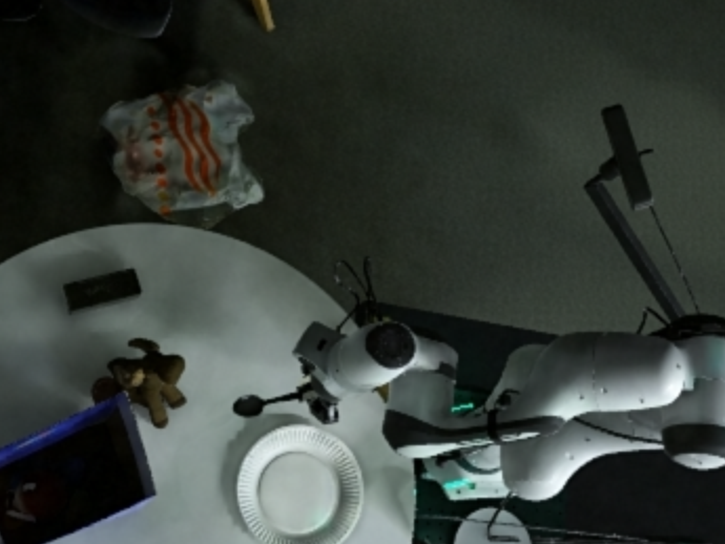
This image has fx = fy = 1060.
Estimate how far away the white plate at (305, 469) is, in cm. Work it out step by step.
True size ≈ 22.5 cm
Edges: (254, 444), (346, 536)
Size in pixels = √((346 - 254)² + (536 - 444)²) = 130 px
Distance from the camera = focal length · true size / size in pixels = 1060 · 22.5 / 130 = 183.5 cm
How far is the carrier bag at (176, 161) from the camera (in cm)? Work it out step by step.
True size ≈ 35.6 cm
Edges: (118, 177), (239, 145)
Size in pixels = √((239 - 118)² + (177 - 145)²) = 125 px
Distance from the camera = focal length · true size / size in pixels = 1060 · 35.6 / 125 = 301.9 cm
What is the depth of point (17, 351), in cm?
176.0
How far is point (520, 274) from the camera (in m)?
3.34
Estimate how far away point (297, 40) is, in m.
3.33
